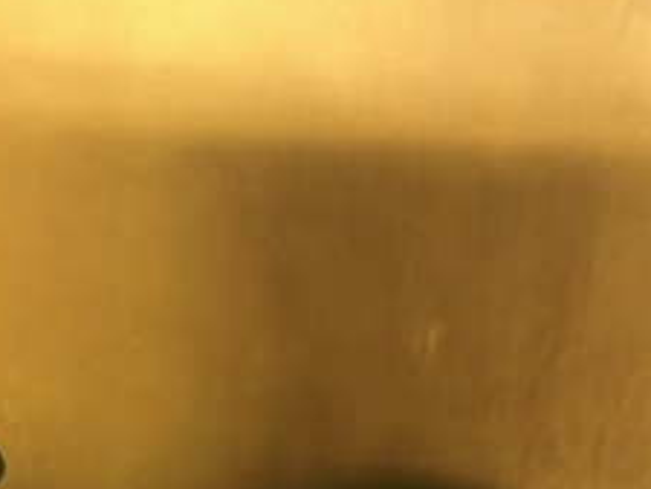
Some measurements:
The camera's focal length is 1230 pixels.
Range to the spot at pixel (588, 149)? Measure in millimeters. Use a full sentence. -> From the viewpoint of this photo, the spot at pixel (588, 149) is 163 millimeters away.
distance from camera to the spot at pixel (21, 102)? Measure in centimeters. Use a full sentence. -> Measured from the camera, the spot at pixel (21, 102) is 16.2 centimeters away.
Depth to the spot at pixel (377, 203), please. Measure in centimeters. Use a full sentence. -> Relative to the camera, the spot at pixel (377, 203) sits at a depth of 16.5 centimeters.
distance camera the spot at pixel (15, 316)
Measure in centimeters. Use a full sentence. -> The spot at pixel (15, 316) sits 17.0 centimeters from the camera.
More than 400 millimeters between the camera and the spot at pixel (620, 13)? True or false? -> False
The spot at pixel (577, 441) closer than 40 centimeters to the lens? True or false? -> True
